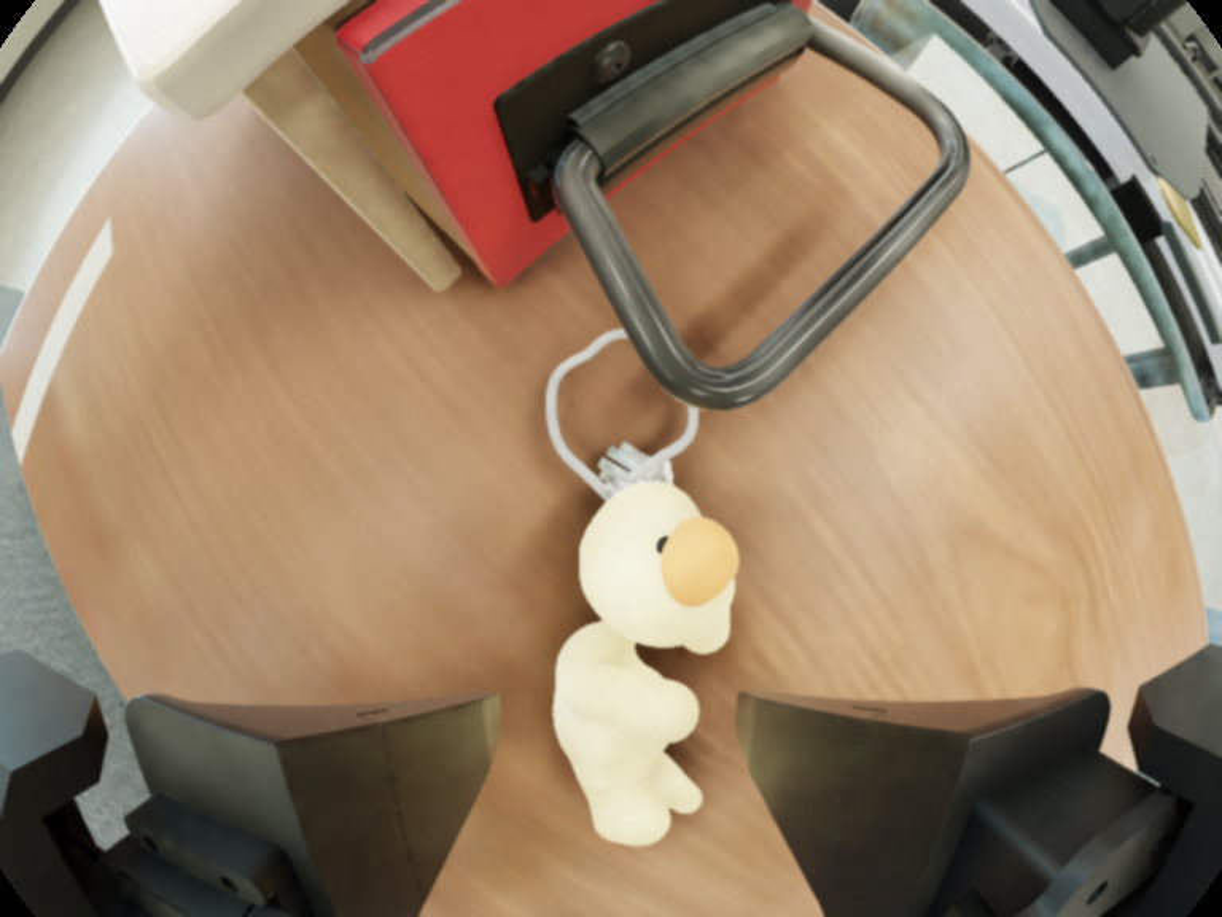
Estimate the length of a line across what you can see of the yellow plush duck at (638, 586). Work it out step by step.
Actual span: about 3.0 cm
Endpoints: (582, 588), (734, 584)
Span in pixels = sqrt((734 - 582)^2 + (588 - 584)^2) = 152 px
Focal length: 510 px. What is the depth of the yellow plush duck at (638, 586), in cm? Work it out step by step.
Depth = focal length * actual span / span in pixels = 510 * 3.0 / 152 = 10.1 cm
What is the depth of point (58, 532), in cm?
12.4
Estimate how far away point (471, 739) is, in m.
0.084
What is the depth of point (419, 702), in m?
0.078
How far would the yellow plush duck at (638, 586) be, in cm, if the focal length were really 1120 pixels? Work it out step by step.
Depth = focal length * actual span / span in pixels = 1120 * 3.0 / 152 = 22.1 cm
